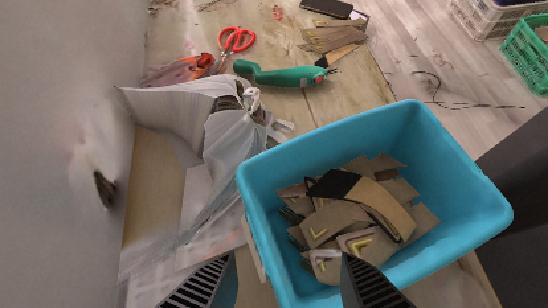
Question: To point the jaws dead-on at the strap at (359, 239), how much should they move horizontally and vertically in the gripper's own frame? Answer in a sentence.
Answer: Move the gripper 10 centimetres to the right and 13 centimetres down.

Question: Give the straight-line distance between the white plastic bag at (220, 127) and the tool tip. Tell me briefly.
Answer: The white plastic bag at (220, 127) is 33 centimetres away.

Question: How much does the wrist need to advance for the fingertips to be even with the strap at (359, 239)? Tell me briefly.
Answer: Looks like 19 centimetres.

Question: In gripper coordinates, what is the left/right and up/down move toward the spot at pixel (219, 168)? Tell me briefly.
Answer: Shift 13 centimetres to the left and 5 centimetres down.

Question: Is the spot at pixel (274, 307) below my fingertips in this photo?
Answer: Yes.

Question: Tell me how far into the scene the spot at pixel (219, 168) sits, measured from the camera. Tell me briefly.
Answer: Around 42 centimetres.

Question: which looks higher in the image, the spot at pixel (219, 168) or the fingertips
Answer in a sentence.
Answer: The spot at pixel (219, 168) is higher in the image.

